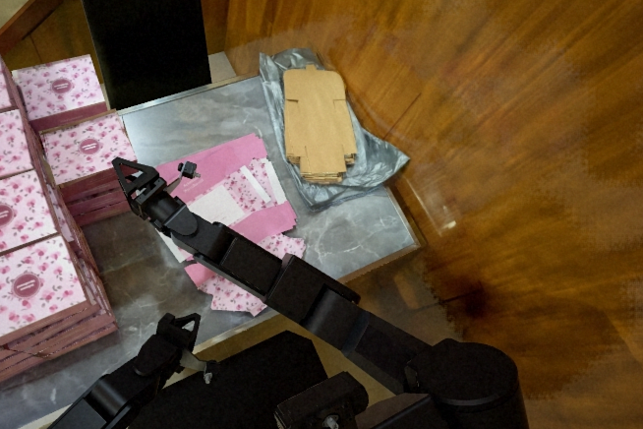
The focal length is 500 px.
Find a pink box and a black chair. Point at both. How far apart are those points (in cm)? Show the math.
Pink box: at (5, 285), depth ≈ 75.1 cm
Black chair: at (167, 52), depth ≈ 143.9 cm
Difference in the image plane ≈ 53.3 cm
Depth difference = 143.9 - 75.1 = 68.8 cm
Straight-line distance = √(difference in the image plane² + depth difference²) = √(53.3² + 68.8²) = 87.0 cm
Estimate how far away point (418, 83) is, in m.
1.140
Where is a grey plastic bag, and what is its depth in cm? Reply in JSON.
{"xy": [368, 162], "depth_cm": 132.8}
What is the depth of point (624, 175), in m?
0.779
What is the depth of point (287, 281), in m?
0.909
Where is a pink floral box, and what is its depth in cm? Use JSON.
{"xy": [99, 317], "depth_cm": 90.7}
